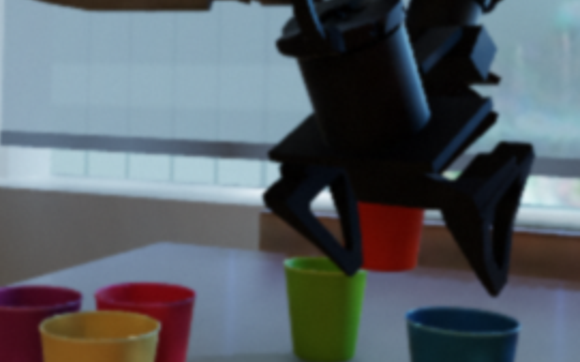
From this vantage point, how far off is the green plastic cup located at 317,296? Give it in millimeters. Return JSON.

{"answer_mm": 788}

So how far away from us is the blue plastic cup located at 467,343 in this picture? Give it in millimeters. Return JSON.

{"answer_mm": 594}

Figure out whether the spot at 105,236 or the spot at 307,172 is nearer the camera. Return JSON.

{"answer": "spot at 307,172"}

For the log: distance between the green plastic cup located at 317,296 and the blue plastic cup located at 467,343? Give it in millimeters. Return JSON.

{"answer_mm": 214}

